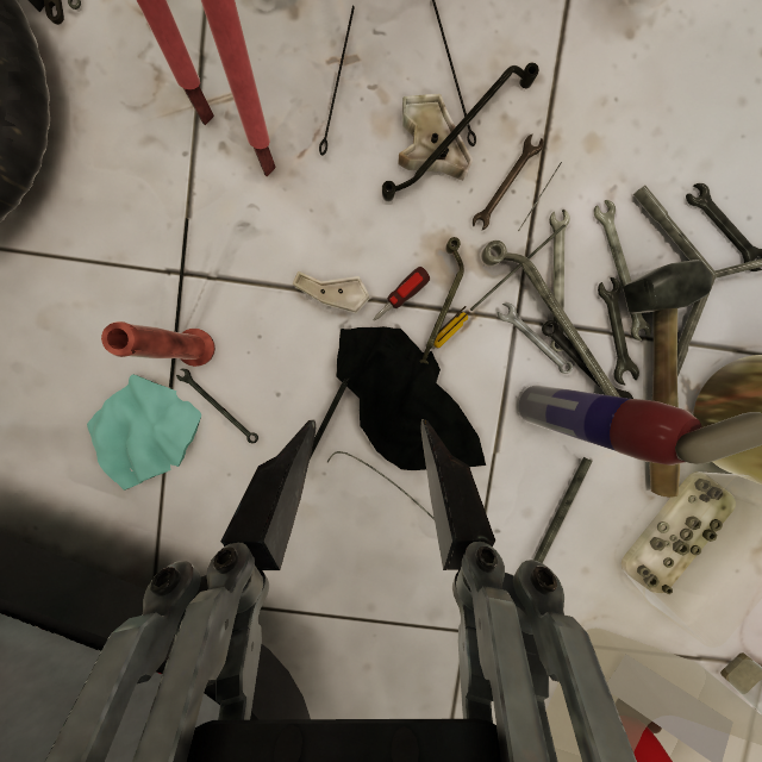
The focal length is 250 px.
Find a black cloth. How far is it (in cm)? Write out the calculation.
Location: (375, 354)
Edge pixels: (360, 426), (436, 383)
Span in pixels = sqrt((436 - 360)^2 + (426 - 383)^2) = 87 px
Real span ≈ 10.0 cm
Distance from the camera = focal length * real span / span in pixels = 250 * 10.0 / 87 = 28.7 cm
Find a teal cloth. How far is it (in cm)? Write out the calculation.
Location: (131, 418)
Edge pixels: (107, 474), (176, 394)
Span in pixels = sqrt((176 - 107)^2 + (474 - 394)^2) = 106 px
Real span ≈ 11.5 cm
Distance from the camera = focal length * real span / span in pixels = 250 * 11.5 / 106 = 27.1 cm
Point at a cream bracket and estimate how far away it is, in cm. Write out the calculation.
Location: (349, 298)
Edge pixels: (300, 290), (369, 295)
Span in pixels = sqrt((369 - 300)^2 + (295 - 290)^2) = 69 px
Real span ≈ 7.5 cm
Distance from the camera = focal length * real span / span in pixels = 250 * 7.5 / 69 = 27.2 cm
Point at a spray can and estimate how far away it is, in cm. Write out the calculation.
Location: (594, 417)
Edge pixels: (635, 459), (643, 400)
Span in pixels = sqrt((643 - 635)^2 + (459 - 400)^2) = 60 px
Real span ≈ 4.6 cm
Distance from the camera = focal length * real span / span in pixels = 250 * 4.6 / 60 = 19.2 cm
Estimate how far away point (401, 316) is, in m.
0.285
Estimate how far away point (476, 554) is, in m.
0.065
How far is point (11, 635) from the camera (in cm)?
17.8
